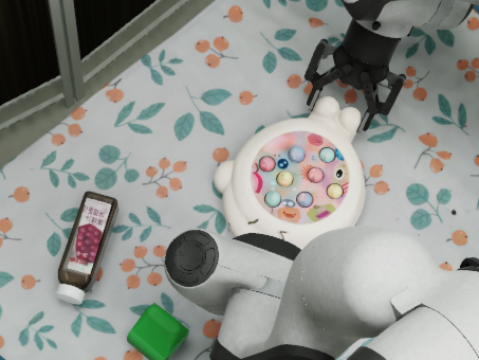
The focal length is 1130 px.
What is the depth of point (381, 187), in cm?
170.9
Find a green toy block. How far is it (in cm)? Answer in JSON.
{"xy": [160, 339], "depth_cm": 161.0}
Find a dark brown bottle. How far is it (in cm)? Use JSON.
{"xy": [97, 215], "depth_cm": 166.1}
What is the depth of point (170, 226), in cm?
170.2
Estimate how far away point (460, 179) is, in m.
1.71
